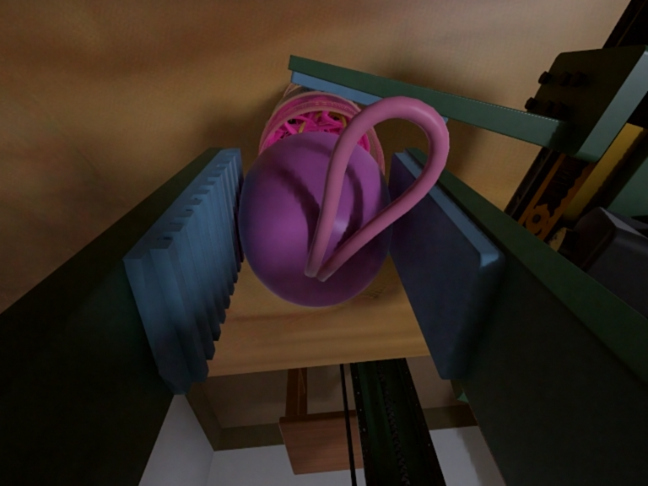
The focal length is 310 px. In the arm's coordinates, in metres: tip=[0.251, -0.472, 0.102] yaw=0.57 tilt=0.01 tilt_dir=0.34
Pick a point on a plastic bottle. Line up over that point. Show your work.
Plastic bottle: at (304, 97)
Spot straight below the gripper: (313, 170)
Offset right in the picture ≈ -0.002 m
Offset up in the picture ≈ 0.020 m
Picture right, in the arm's axes = (cos(yaw), sin(yaw)) = (cos(0.57), sin(0.57)) = (0.842, 0.540)
Picture up, in the arm's axes = (-sin(yaw), cos(yaw)) = (-0.540, 0.842)
Move = offset right * picture right + offset up * picture up = -0.002 * (0.842, 0.540) + 0.020 * (-0.540, 0.842) = (-0.012, 0.016) m
New position = tip + move = (0.251, -0.472) + (-0.012, 0.016) = (0.239, -0.456) m
Length of the move = sqrt((-0.012)^2 + 0.016^2) = 0.02000 m
Already lined up (within 0.02 m)? 0.02000 >= 0.02, so no
